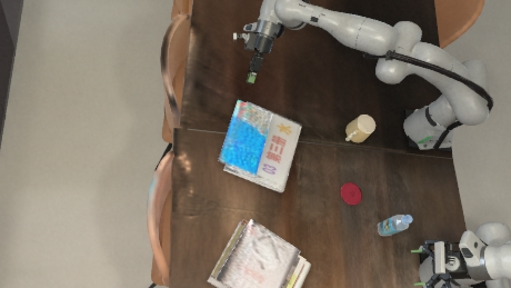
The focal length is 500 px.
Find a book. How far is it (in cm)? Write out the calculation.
Pixel: (267, 275)
Opposite edges: (232, 249), (285, 281)
Apparent size = √((285 − 232)² + (281 − 249)²) = 62 px
Physical size ≈ 20.6 cm
Distance = focal length × physical size / apparent size = 500 × 20.6 / 62 = 166.1 cm
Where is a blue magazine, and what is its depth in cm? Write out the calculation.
Pixel: (243, 141)
Opposite edges: (227, 132), (265, 144)
Apparent size = √((265 − 227)² + (144 − 132)²) = 40 px
Physical size ≈ 15.0 cm
Distance = focal length × physical size / apparent size = 500 × 15.0 / 40 = 187.5 cm
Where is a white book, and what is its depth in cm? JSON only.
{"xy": [271, 175], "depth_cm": 184.2}
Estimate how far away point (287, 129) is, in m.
1.926
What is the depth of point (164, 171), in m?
1.800
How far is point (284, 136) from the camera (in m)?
1.913
